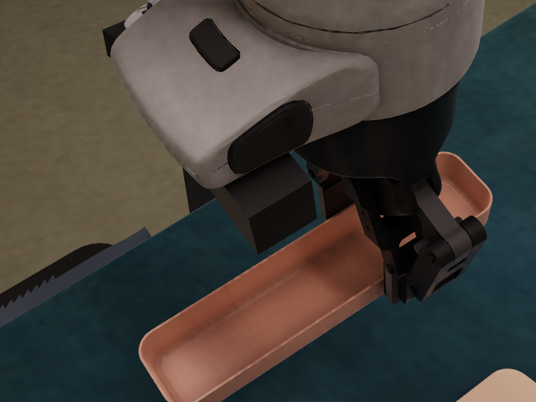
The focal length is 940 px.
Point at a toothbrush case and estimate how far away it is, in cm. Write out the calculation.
Pixel: (220, 354)
Edge pixels: (242, 273), (292, 353)
Span in pixels = sqrt((292 - 242)^2 + (353 - 273)^2) = 94 px
Physical span: about 4.8 cm
Distance from the camera = focal length * physical span / span in pixels = 940 * 4.8 / 94 = 48.0 cm
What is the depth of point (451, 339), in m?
0.592
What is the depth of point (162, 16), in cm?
32.0
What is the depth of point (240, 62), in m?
0.303
